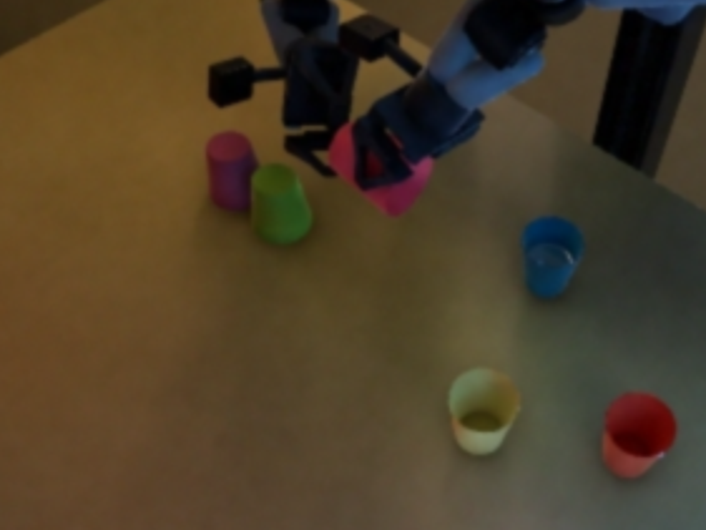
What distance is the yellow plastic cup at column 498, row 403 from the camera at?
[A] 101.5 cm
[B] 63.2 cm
A
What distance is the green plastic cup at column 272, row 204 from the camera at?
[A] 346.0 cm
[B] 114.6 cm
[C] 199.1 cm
B
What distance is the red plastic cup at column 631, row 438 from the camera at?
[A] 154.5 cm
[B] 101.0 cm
B
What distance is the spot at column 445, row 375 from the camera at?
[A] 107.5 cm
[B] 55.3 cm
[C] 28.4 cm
A
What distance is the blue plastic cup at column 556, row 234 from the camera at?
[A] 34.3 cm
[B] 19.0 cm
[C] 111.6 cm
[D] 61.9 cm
C
